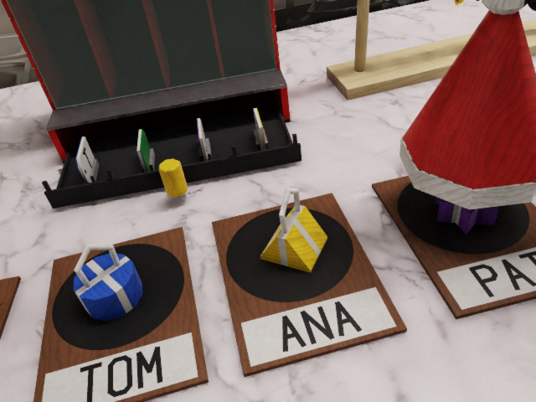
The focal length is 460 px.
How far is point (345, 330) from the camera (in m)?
0.323
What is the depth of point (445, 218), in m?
0.387
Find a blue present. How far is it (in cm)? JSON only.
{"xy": [102, 295], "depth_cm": 33.9}
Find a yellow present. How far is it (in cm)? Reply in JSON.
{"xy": [298, 245], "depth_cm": 36.1}
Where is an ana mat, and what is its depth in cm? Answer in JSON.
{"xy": [272, 307], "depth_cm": 34.5}
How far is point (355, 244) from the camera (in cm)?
38.3
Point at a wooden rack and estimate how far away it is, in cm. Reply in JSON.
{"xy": [431, 64], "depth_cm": 58.6}
